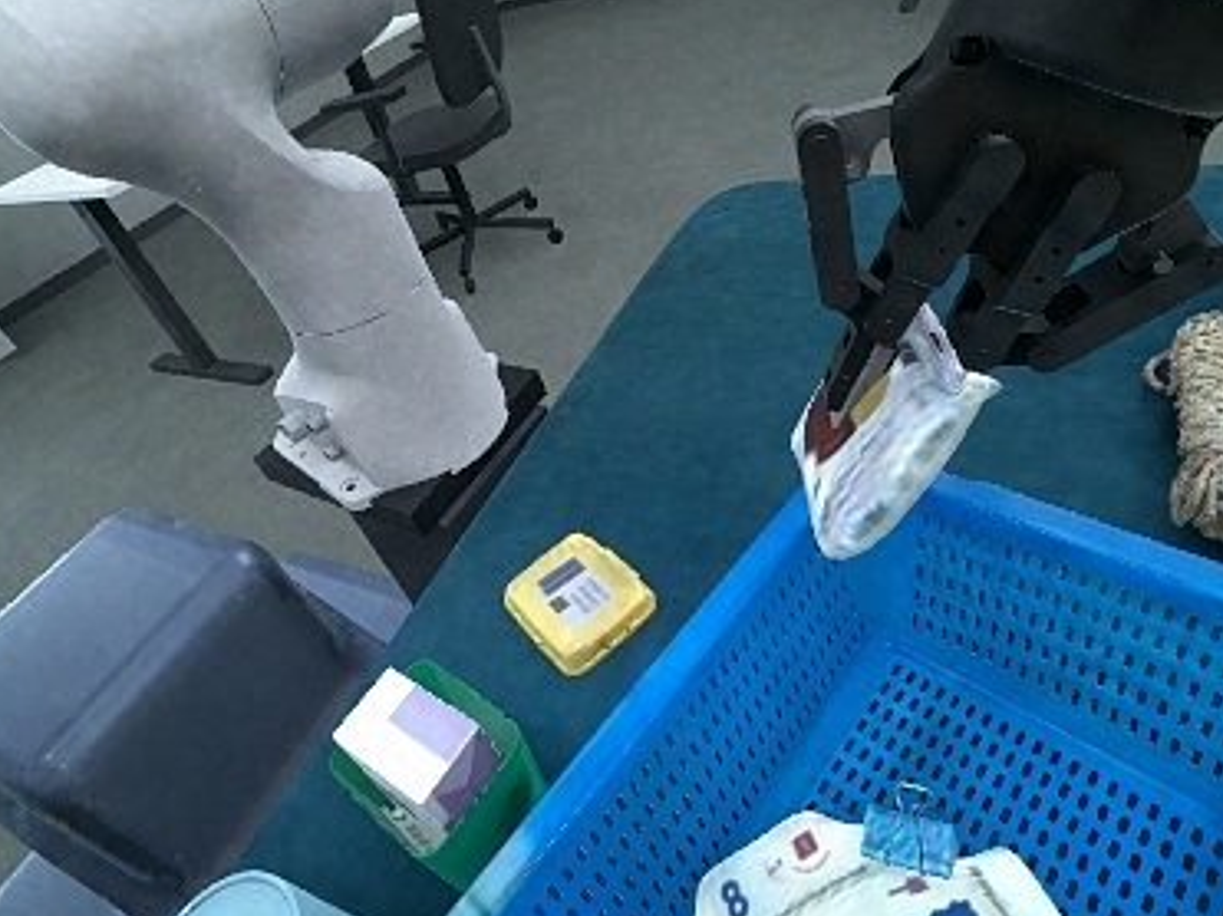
Distance from the white purple box at (407, 726) to the small white snack packet at (845, 499)? No need to be exact. about 23 cm
How much does the white purple box at (407, 726) measure along its longest side? No need to be exact. about 7 cm
